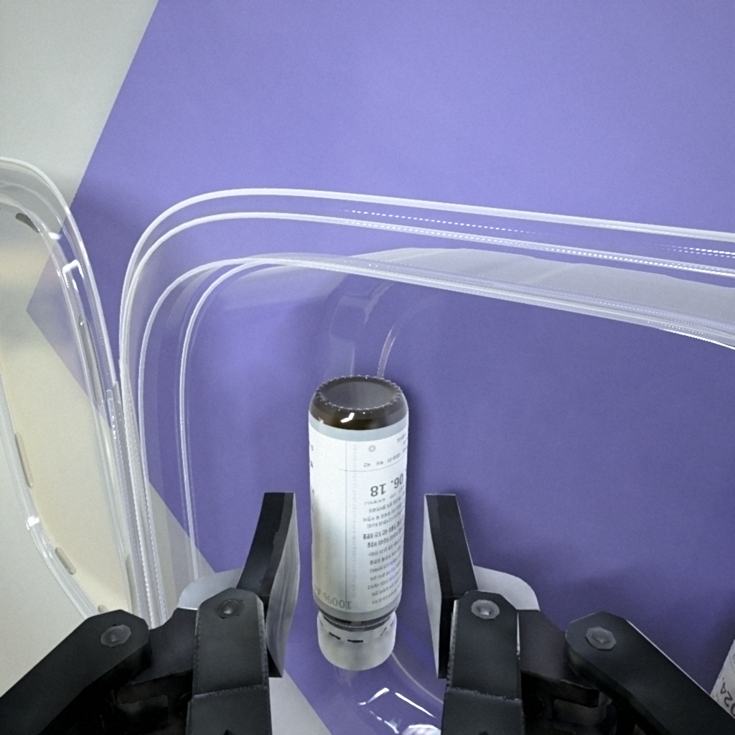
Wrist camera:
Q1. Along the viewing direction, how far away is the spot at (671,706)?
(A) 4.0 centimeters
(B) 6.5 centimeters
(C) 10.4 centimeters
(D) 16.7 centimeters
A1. C

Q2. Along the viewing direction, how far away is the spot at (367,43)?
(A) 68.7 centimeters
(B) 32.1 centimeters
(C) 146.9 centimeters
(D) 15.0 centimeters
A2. D

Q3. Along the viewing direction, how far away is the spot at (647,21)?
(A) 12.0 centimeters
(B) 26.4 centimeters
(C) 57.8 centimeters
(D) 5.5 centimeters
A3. A

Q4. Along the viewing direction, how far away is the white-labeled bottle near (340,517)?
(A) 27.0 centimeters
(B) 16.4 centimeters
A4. B

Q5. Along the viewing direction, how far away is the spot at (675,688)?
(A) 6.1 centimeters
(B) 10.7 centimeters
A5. B

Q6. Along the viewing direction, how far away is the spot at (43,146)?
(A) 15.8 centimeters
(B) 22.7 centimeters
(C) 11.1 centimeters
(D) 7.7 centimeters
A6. B

